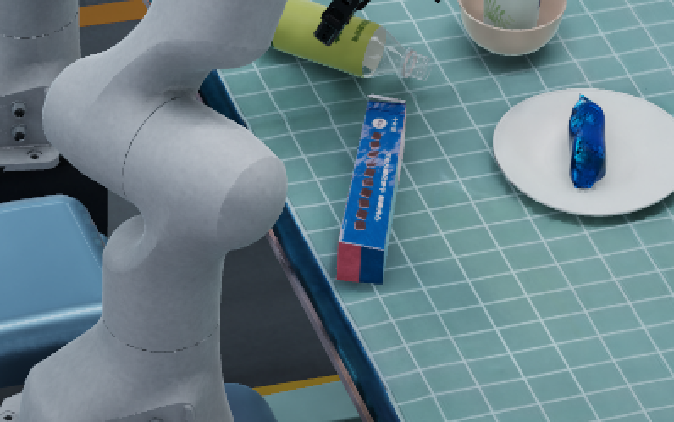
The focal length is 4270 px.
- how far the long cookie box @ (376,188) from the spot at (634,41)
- 0.44 meters
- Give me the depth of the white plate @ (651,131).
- 4.46 meters
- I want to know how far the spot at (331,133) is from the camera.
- 4.45 meters
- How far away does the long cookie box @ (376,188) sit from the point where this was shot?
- 4.29 meters
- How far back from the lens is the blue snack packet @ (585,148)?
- 4.38 meters
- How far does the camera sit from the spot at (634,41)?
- 4.59 meters
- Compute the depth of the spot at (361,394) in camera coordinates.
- 4.15 meters
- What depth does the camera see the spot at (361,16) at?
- 4.60 meters
